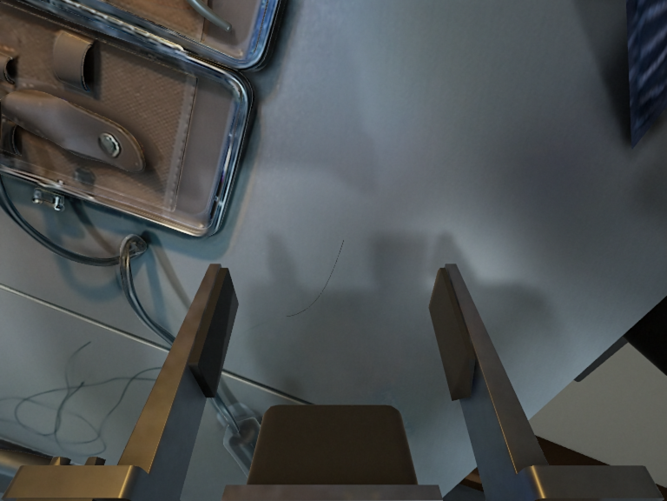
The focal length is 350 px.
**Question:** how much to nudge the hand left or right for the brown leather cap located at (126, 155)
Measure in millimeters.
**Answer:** 94 mm left

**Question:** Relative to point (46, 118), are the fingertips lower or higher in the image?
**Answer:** Lower

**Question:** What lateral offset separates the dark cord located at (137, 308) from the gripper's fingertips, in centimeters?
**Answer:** 9.9 cm left

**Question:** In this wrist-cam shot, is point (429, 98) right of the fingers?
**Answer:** Yes

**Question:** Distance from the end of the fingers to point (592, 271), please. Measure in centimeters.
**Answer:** 16.5 cm

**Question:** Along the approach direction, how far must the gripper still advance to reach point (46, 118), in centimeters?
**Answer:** 5.9 cm

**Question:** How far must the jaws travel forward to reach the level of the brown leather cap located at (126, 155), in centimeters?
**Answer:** 5.2 cm

